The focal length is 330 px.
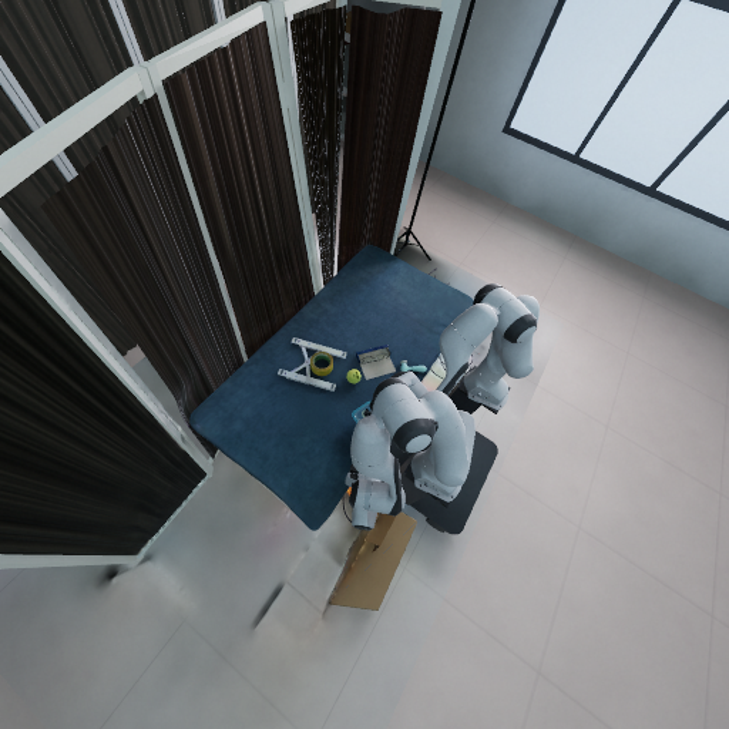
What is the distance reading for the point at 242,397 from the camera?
143.2 cm

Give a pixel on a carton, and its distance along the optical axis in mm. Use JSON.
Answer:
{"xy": [365, 556], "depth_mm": 1700}

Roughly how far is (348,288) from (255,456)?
3.276ft

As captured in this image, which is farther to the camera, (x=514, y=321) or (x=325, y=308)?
(x=325, y=308)

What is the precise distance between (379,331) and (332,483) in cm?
78.5

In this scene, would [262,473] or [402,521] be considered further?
[402,521]

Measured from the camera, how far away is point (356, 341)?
1645mm

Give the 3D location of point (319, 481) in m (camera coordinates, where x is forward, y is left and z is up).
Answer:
(1.297, 0.179, -0.468)

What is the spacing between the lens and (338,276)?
184.4 cm

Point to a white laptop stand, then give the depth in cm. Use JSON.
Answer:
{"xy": [331, 350], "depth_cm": 157.9}

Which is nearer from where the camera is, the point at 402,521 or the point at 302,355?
the point at 302,355

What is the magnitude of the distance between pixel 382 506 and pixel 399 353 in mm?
791

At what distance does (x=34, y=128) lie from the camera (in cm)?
127.4

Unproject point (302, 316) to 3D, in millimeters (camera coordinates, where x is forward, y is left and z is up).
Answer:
(1681, 320, 246)

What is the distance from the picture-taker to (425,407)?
846mm

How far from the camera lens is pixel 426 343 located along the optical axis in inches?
66.29

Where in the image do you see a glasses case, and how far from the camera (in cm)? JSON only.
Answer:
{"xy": [372, 368], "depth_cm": 157.6}

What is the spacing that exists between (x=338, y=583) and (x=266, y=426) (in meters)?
0.912

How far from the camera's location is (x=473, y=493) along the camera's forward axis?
1.899 m

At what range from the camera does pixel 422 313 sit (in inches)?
70.02
